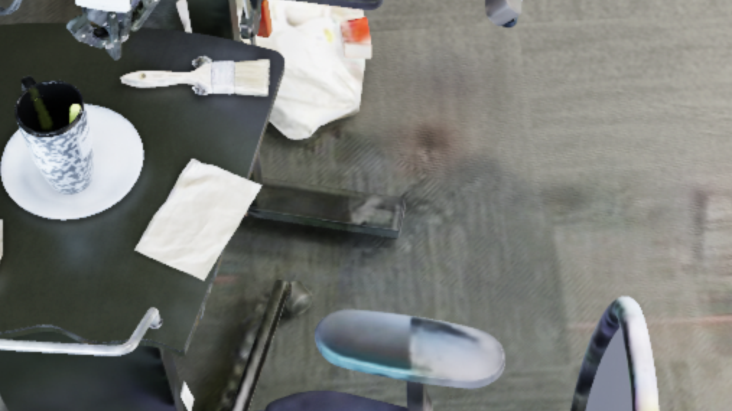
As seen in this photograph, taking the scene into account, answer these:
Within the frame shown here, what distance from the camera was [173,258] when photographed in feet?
6.33

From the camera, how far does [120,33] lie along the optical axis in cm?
190.0

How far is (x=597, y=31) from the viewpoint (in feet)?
9.98

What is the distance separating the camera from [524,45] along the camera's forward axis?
302.3 cm

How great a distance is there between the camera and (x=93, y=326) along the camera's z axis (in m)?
1.88

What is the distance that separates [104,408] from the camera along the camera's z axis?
212.6cm

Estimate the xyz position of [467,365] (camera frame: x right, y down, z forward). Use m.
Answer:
(0.132, 0.209, 1.925)

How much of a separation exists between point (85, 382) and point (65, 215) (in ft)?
0.84

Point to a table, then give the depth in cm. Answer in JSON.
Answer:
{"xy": [68, 397], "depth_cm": 211.1}

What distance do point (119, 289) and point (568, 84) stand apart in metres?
1.33

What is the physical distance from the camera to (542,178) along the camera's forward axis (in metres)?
2.83

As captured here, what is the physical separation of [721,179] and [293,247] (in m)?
0.83

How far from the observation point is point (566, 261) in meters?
2.73

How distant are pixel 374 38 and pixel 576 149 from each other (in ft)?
1.61

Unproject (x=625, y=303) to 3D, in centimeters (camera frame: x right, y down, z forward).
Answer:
(28.3, 10.7, 160.0)

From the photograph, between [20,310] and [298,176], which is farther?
[298,176]

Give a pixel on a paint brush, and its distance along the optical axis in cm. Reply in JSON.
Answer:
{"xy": [205, 82], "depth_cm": 207.9}
